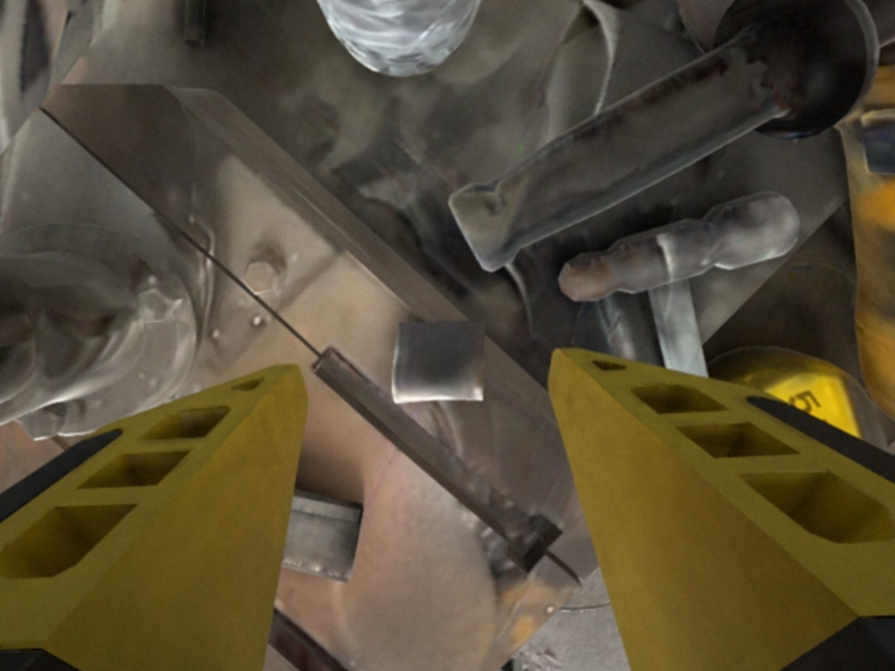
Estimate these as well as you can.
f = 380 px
Moving straight along its axis, the tool tip reaches the level of the grey hammer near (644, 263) after 67mm.
From the fingertips, the distance to pixel (3, 303) comes to 113mm.
With respect to the gripper tips, the lateral displacement of the grey hammer is 92mm right.
